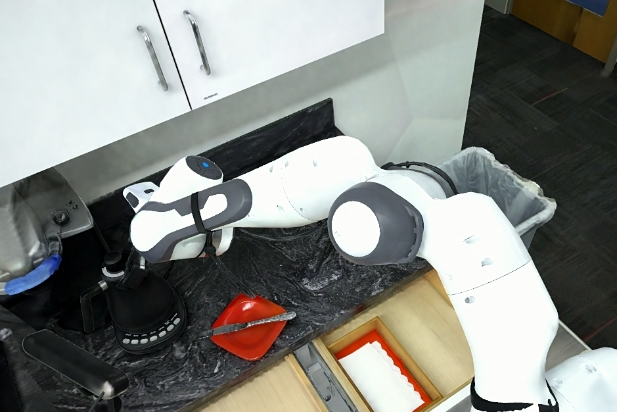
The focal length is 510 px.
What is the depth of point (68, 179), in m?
1.276
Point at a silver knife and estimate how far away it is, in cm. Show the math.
Location: (219, 331)
Opposite edges: (197, 335), (295, 314)
Size in the image = √((295 − 197)² + (335 − 314)²) = 100 px
True size ≈ 22.7 cm
Distance = focal length × true size ÷ size in the image = 510 × 22.7 ÷ 100 = 115.8 cm
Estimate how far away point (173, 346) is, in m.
1.168
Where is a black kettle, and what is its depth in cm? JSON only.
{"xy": [145, 301], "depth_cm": 111.2}
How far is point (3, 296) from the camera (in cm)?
107.7
